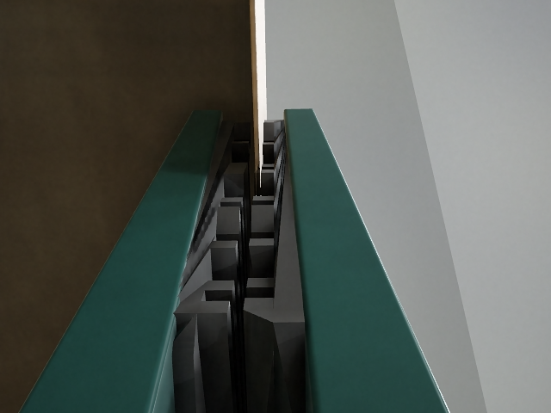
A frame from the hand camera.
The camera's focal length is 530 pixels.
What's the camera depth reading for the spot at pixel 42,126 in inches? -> 3.5 inches
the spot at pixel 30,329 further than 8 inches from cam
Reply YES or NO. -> NO
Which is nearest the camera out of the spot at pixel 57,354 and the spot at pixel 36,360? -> the spot at pixel 57,354
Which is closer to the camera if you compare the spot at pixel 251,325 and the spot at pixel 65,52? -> the spot at pixel 251,325
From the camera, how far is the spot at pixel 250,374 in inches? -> 1.5 inches
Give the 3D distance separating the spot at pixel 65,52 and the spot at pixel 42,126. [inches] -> 0.5 inches
